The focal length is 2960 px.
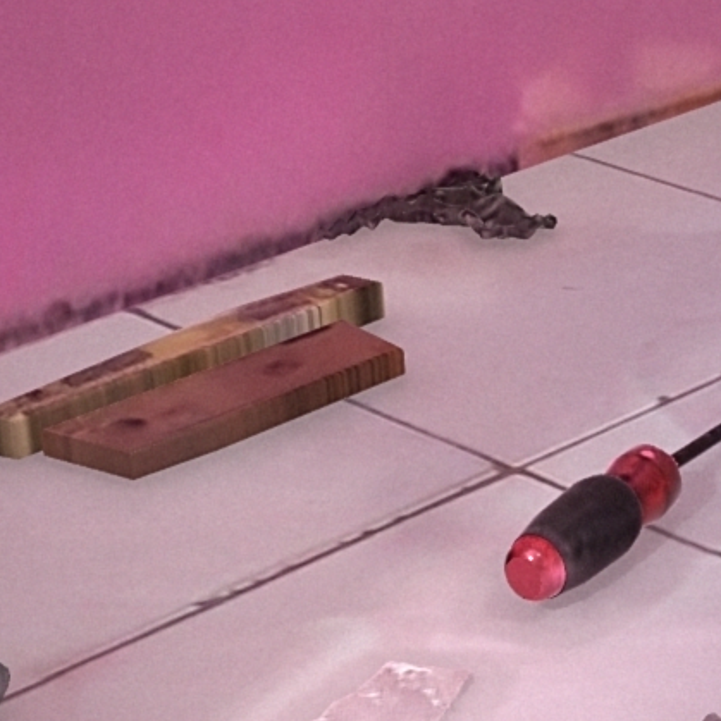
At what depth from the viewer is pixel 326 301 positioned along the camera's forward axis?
4.585 feet

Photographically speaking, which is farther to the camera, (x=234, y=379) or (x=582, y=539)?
(x=234, y=379)

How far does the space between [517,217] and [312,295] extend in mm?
159

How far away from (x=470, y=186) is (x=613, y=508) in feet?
1.393

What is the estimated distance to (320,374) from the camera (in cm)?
133.3

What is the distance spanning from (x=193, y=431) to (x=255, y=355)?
0.271 ft

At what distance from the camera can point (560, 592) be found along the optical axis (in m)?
1.138

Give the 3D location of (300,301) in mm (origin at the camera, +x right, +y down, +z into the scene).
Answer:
(-28, -28, 1399)

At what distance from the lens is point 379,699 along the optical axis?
1085 mm

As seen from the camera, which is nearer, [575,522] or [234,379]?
[575,522]

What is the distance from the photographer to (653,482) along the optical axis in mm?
1185

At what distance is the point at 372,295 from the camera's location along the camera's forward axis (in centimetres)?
141.5

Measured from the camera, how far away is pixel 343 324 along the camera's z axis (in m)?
1.385

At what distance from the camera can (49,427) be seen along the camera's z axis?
129.9cm

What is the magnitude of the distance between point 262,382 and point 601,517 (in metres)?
0.230

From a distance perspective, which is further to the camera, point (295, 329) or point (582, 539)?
point (295, 329)

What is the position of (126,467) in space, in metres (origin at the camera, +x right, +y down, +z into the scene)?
(-0.100, 0.046, 1.273)
